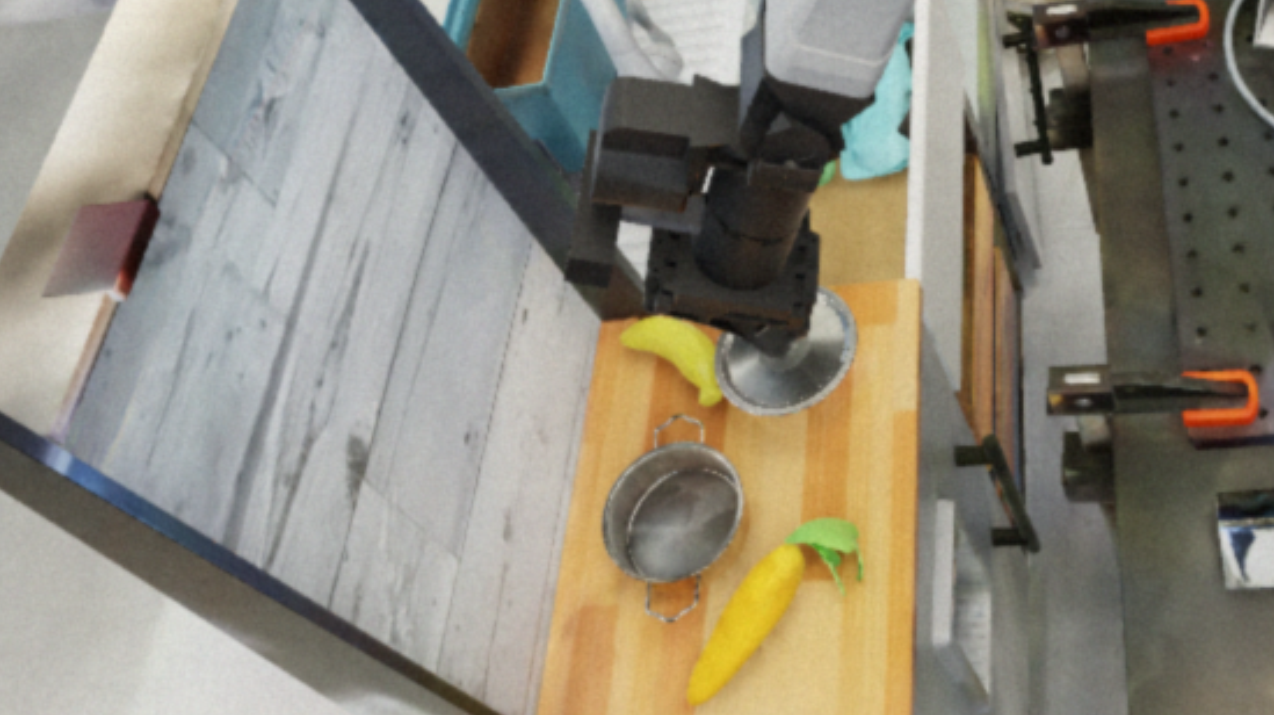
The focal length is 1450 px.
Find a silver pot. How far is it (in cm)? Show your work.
Position in the image: (683, 523)
Endpoints: (626, 573), (728, 458)
Span in the image = √((728 - 626)² + (573 - 458)²) = 154 px
Actual span ≈ 9.8 cm
Depth = focal length × actual span / span in the image = 1450 × 9.8 / 154 = 92.3 cm
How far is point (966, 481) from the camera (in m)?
1.169
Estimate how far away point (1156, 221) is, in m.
0.853
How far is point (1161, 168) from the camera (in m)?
0.858
